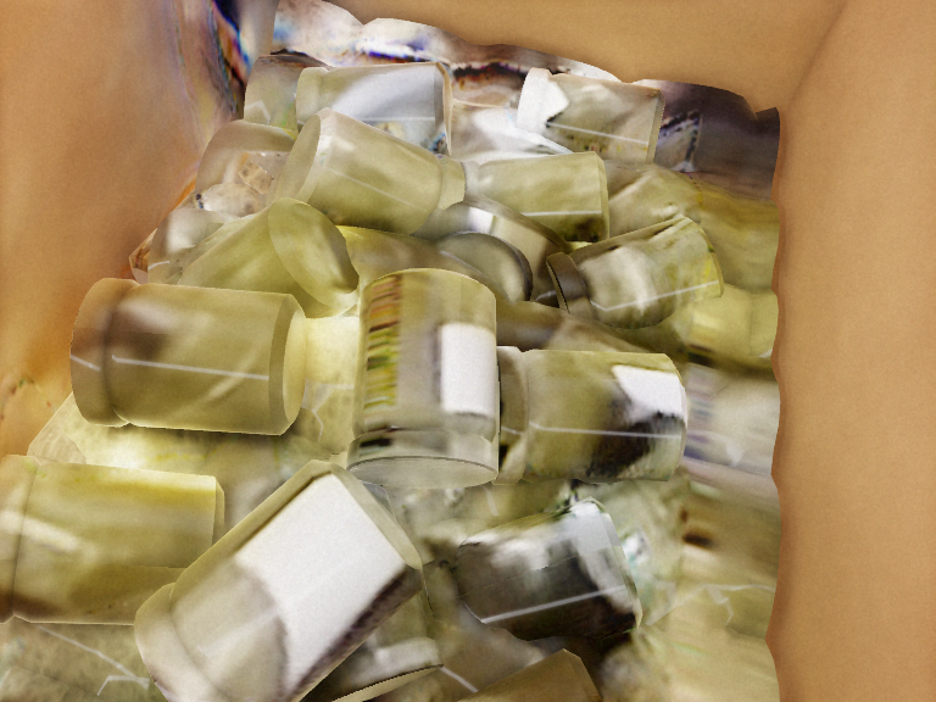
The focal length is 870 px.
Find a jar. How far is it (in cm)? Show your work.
Location: (296, 562)
Edges: (166, 698), (387, 510)
Size in the image = sqrt((387 - 166)^2 + (698 - 510)^2) = 290 px
Actual size ≈ 12.9 cm
Distance = focal length * actual size / size in the image = 870 * 12.9 / 290 = 38.7 cm
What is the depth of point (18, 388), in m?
0.562
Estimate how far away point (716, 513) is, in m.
0.533
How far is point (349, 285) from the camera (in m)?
0.569
